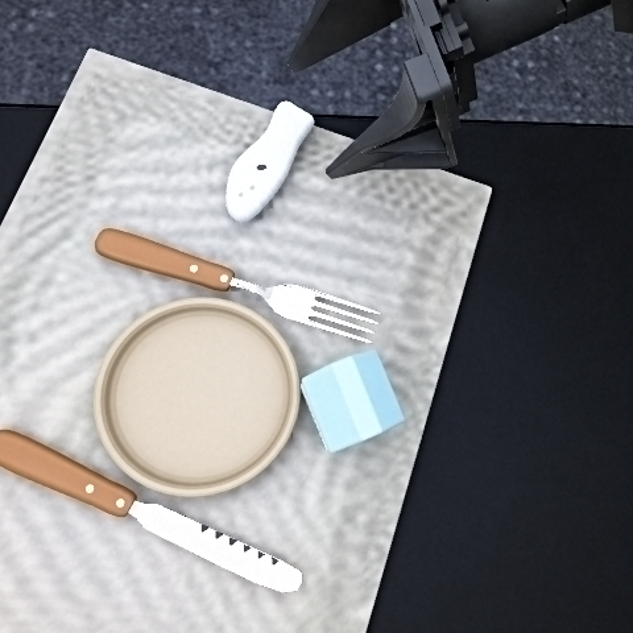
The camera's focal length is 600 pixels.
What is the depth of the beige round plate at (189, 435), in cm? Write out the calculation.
Real span ≈ 12.4 cm
Edge pixels: (93, 396), (300, 396)
Apparent span = 300 - 93 = 207 px
Distance from the camera = focal length · real span / apparent span = 600 · 12.4 / 207 = 35.9 cm
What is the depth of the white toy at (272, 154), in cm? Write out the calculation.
Real span ≈ 9.1 cm
Edge pixels: (229, 213), (304, 112)
Apparent span = √((304 - 229)² + (213 - 112)²) = 126 px
Distance from the camera = focal length · real span / apparent span = 600 · 9.1 / 126 = 43.3 cm
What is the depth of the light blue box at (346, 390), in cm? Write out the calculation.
Real span ≈ 4.6 cm
Edge pixels: (335, 361), (366, 438)
Apparent span = √((366 - 335)² + (438 - 361)²) = 83 px
Distance from the camera = focal length · real span / apparent span = 600 · 4.6 / 83 = 33.3 cm
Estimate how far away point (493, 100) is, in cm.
132.3
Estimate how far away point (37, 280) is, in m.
0.388
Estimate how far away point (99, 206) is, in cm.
40.4
